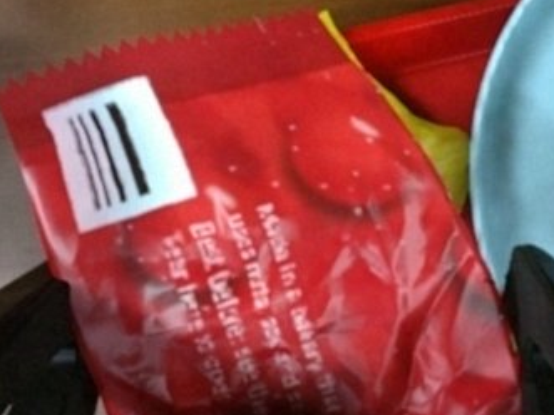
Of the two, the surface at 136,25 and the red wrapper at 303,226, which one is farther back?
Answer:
The surface at 136,25, by depth.
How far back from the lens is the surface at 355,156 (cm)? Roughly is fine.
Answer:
That's 9 cm.
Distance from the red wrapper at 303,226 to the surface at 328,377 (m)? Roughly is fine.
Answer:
About 0.02 m.
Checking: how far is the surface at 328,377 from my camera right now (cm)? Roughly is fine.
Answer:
Approximately 8 cm.
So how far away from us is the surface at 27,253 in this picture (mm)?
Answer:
Around 229 mm.
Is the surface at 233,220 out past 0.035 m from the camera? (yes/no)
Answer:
Yes.
